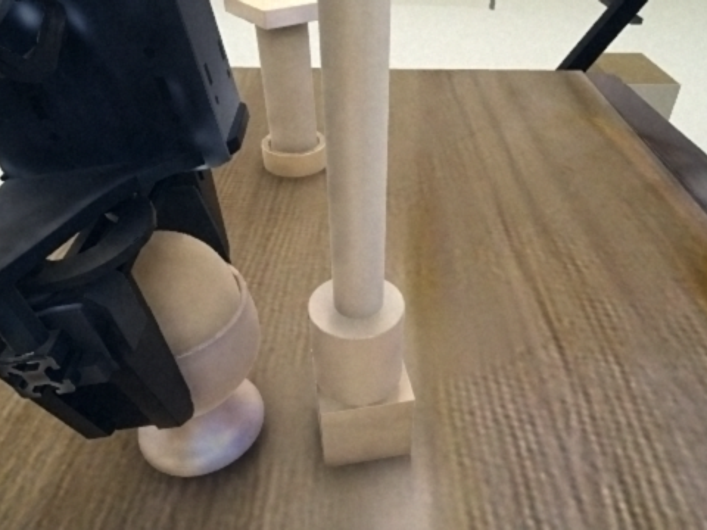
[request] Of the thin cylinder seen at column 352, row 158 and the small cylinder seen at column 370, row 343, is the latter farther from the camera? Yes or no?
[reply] yes
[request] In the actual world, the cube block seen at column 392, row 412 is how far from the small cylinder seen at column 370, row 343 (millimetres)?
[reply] approximately 33 millimeters
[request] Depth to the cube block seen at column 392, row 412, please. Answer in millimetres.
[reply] approximately 172 millimeters
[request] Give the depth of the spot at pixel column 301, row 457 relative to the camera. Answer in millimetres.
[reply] approximately 189 millimeters
